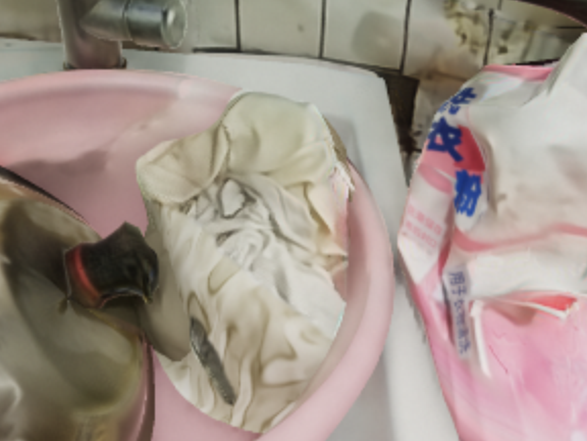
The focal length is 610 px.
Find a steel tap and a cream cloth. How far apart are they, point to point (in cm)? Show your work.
Steel tap: pixel (90, 25), depth: about 46.3 cm
Cream cloth: pixel (249, 186), depth: about 41.9 cm
Difference in the image plane: about 17.6 cm
Depth difference = 46.3 - 41.9 = 4.4 cm
Straight-line distance = sqrt(difference in the image plane^2 + depth difference^2) = sqrt(17.6^2 + 4.4^2) = 18.1 cm
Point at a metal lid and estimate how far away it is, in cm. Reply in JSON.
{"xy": [51, 370], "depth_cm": 33.7}
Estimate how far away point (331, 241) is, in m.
0.384
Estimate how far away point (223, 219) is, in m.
0.391
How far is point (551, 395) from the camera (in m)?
0.287
